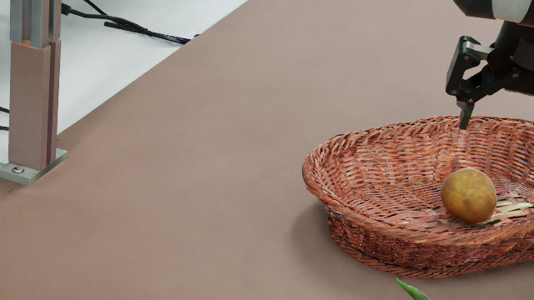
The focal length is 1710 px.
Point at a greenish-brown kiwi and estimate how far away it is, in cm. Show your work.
Pixel: (471, 189)
Edge pixels: (440, 195), (496, 195)
Size in the image = 496 − 440 = 56 px
Real size ≈ 5.8 cm
Distance from the camera = focal length × real size / size in the image = 1710 × 5.8 / 56 = 177.1 cm
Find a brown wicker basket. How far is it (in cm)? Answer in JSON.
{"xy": [403, 247], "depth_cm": 169.6}
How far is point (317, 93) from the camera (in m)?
2.113
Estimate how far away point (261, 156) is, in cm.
194.5
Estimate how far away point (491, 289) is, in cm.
172.3
